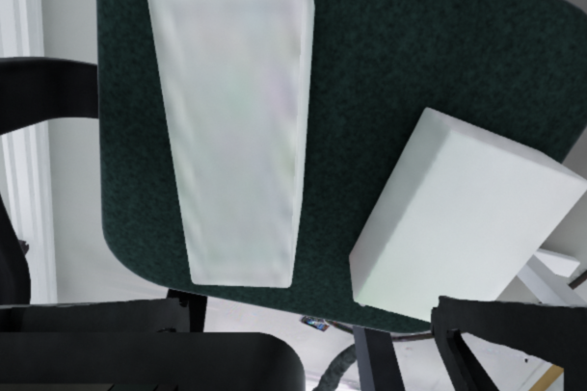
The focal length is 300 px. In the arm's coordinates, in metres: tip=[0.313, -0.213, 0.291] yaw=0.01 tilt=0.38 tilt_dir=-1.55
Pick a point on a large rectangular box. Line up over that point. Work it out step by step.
Large rectangular box: pixel (209, 36)
Going straight down, the gripper lands at: (315, 146)
Error right in the image ≈ -0.053 m
Error up in the image ≈ 0.099 m
Image right, in the arm's axes = (cos(yaw), sin(yaw)) = (cos(0.01), sin(0.01)) = (1.000, 0.010)
Image up, in the arm's axes = (-sin(yaw), cos(yaw)) = (-0.010, 1.000)
Move = error right × image right + error up × image up = -0.053 × (1.000, 0.010) + 0.099 × (-0.010, 1.000) = (-0.054, 0.098) m
Target = tip + move = (0.313, -0.213) + (-0.054, 0.098) = (0.259, -0.115) m
Length of the move = √((-0.054)² + 0.098²) = 0.112 m
Lined up already (within 0.02 m)? 0.112 ≥ 0.02, so no
